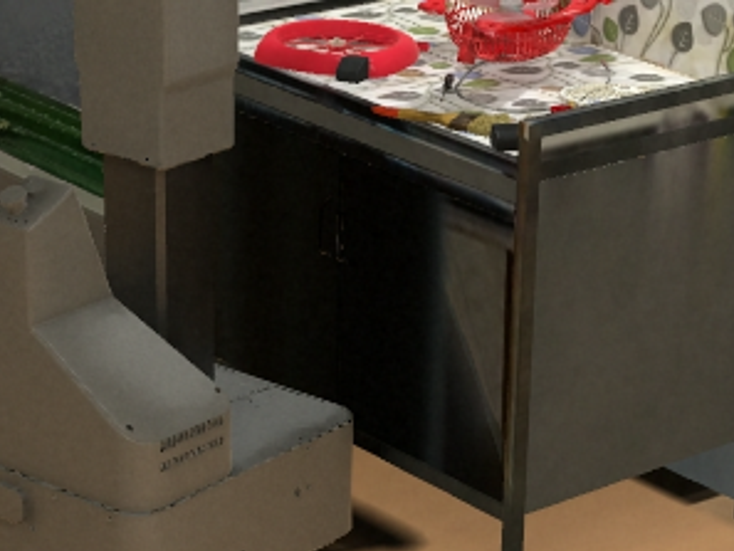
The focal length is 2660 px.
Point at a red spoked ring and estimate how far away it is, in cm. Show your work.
Location: (406, 53)
Edges: (262, 38), (417, 60)
Size in the image = √((417 − 262)² + (60 − 38)²) = 157 px
True size ≈ 24.3 cm
Distance from the camera = focal length × true size / size in the image = 2660 × 24.3 / 157 = 411.7 cm
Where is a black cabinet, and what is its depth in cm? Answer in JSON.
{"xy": [438, 347], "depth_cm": 397.7}
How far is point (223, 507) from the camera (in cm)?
383.1
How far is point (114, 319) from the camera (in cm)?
380.1
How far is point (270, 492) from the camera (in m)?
3.914
